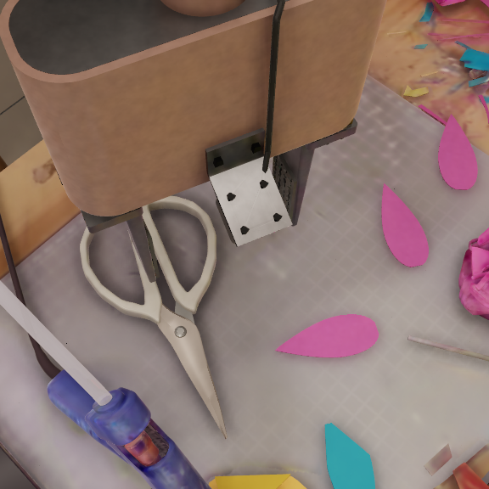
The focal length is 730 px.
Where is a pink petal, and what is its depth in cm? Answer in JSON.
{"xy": [345, 338], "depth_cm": 44.8}
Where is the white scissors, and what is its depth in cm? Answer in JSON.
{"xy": [184, 328], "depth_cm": 44.5}
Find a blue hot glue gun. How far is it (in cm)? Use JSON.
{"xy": [122, 417], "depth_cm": 33.2}
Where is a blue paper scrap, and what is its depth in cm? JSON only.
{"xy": [485, 59], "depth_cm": 54.3}
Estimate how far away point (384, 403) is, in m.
0.43
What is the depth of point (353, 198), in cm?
50.0
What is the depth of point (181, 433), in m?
0.42
